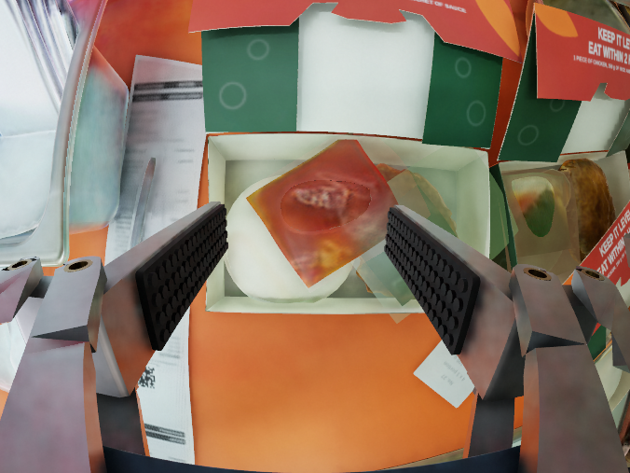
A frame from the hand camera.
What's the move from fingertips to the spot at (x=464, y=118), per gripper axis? 9.3cm right / 5.6cm up / 4.6cm forward
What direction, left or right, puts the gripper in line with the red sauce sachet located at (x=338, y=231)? Right
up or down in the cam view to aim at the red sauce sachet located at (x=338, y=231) Down
